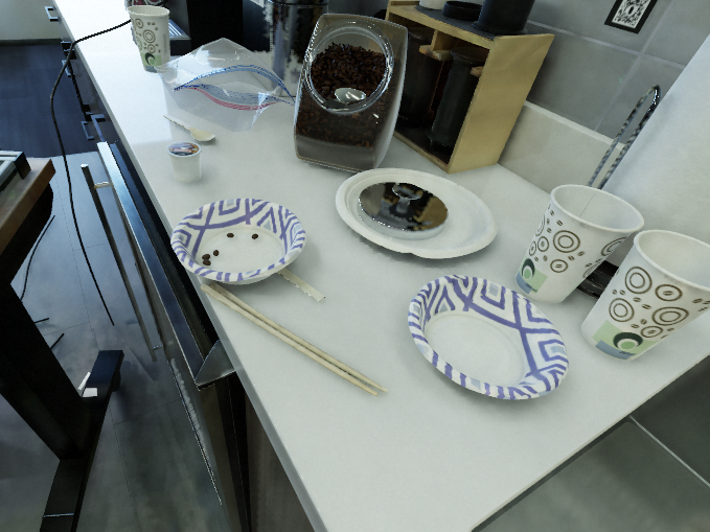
Operator: For the log: distance between the transparent container seen at [326, 137] and the silver lid seen at [407, 209]? Round it. Reply in plain English.
Robot: Roughly 6 in.
Operator: what is distance of the bowl seen at [222, 216] to the camera
Round it. Reply in plain English.
Robot: Estimated at 19 in.
Operator: Depth reading at the silver lid seen at [407, 209]? Round it. Reply in plain English.
Robot: I'd say 22 in.
Operator: What distance is there between the spot at pixel [203, 467] and the paper cup seen at [149, 25]? Round it. Reply in plain English.
Robot: 44 in or so.
